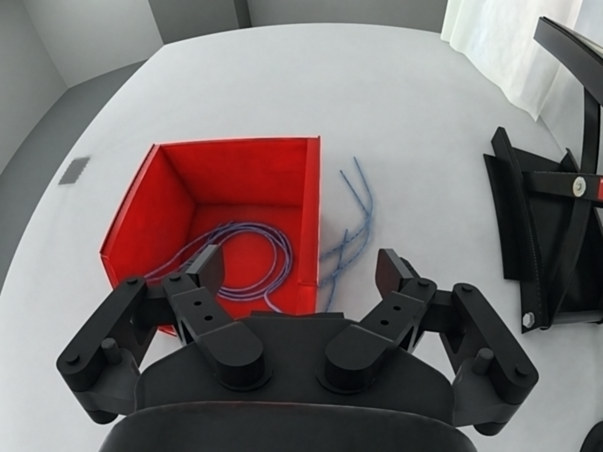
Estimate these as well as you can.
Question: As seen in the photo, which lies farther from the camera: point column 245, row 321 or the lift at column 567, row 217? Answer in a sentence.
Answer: Depth comparison of point column 245, row 321 and the lift at column 567, row 217: the farther is the lift at column 567, row 217.

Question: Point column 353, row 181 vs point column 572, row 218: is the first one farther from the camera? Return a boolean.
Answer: True

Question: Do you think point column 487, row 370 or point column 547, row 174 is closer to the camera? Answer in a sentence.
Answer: When point column 487, row 370 and point column 547, row 174 are compared by distance to the camera, the closer is point column 487, row 370.

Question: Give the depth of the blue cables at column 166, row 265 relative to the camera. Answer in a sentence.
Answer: The camera is separated from the blue cables at column 166, row 265 by 30.6 cm.

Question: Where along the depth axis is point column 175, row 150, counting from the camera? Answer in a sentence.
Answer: The z-distance from the camera to point column 175, row 150 is 32.7 cm.

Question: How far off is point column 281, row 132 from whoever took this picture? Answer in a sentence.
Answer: From the viewpoint of this photo, point column 281, row 132 is 50.7 cm away.

